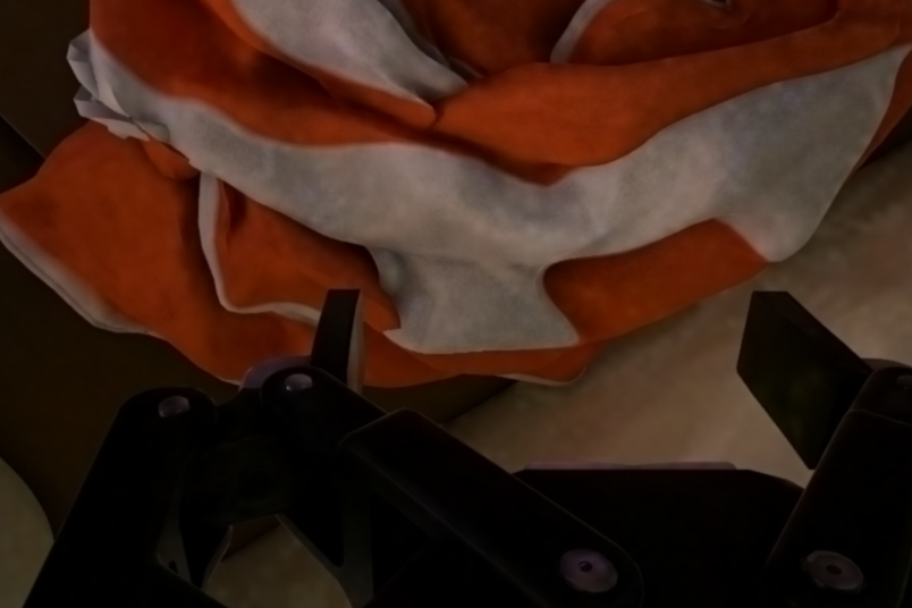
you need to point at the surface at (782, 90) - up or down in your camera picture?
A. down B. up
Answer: B
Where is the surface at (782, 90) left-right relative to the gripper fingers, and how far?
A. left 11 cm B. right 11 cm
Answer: B
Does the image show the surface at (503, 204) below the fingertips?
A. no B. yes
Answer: A
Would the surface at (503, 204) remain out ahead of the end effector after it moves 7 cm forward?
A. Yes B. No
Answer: A
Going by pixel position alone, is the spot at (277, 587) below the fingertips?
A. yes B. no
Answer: A
